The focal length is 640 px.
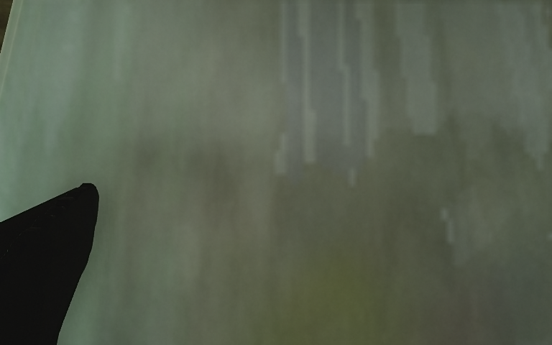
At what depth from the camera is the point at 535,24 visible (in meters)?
0.160

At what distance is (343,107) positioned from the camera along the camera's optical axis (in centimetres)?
13.3

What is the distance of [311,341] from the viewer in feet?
0.375

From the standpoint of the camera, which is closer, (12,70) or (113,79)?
(113,79)

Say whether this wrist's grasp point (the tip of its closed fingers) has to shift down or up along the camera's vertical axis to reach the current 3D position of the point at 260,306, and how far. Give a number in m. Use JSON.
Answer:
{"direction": "down", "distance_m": 0.025}

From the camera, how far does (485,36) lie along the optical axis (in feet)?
0.490

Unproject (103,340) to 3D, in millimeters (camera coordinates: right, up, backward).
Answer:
(-32, -32, -121)

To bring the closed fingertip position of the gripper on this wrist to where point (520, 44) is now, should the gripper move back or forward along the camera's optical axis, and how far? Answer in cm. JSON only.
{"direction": "forward", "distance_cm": 2.0}

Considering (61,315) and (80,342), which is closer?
(61,315)

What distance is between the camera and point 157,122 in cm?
13.8

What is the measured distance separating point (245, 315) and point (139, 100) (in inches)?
2.13

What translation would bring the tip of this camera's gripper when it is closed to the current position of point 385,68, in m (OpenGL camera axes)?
(0.010, 0.022, -0.004)

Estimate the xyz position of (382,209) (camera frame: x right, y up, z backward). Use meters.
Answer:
(0.021, -0.007, -0.124)

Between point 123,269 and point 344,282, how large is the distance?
4.3 cm

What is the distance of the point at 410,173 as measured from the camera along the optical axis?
12.9 cm

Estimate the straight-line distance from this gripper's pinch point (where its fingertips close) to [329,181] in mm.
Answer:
8

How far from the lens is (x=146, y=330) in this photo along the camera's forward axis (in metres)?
0.120

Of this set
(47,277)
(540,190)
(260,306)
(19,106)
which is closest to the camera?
(47,277)

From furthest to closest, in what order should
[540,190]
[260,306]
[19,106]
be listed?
[19,106] > [540,190] > [260,306]

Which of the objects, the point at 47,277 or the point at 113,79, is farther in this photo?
the point at 113,79

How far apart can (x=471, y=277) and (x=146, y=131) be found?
0.238 feet

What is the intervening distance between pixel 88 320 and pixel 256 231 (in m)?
0.037

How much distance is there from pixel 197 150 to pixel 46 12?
0.236 ft

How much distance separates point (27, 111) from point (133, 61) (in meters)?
0.034

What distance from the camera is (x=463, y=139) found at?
135 millimetres

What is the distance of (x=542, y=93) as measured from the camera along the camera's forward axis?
0.151 m

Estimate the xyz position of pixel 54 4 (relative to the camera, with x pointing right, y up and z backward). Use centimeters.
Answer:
(-5.9, 4.5, -17.1)
